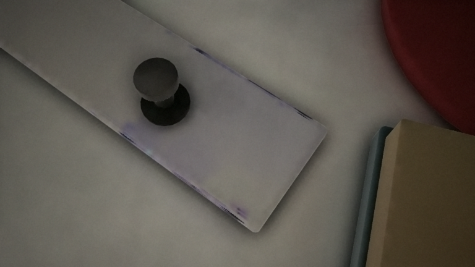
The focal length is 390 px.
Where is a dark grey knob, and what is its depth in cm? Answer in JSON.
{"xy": [156, 85], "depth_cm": 13.4}
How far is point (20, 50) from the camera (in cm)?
16.8
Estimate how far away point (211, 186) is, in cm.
14.3
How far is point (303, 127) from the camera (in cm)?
15.2
